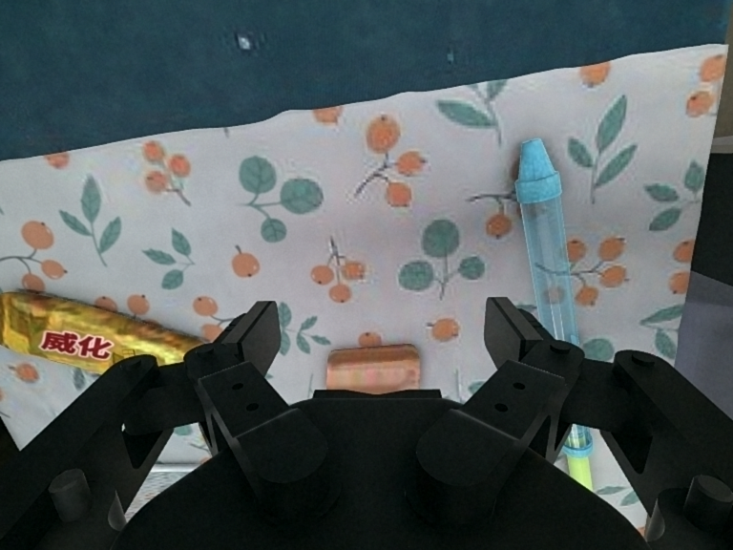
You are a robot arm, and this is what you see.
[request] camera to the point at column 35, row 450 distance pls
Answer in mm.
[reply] 71
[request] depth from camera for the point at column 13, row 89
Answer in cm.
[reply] 28.8
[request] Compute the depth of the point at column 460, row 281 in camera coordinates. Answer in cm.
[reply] 32.7
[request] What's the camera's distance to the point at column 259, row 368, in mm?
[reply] 126
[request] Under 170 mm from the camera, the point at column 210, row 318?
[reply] No
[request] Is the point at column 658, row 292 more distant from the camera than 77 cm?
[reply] No
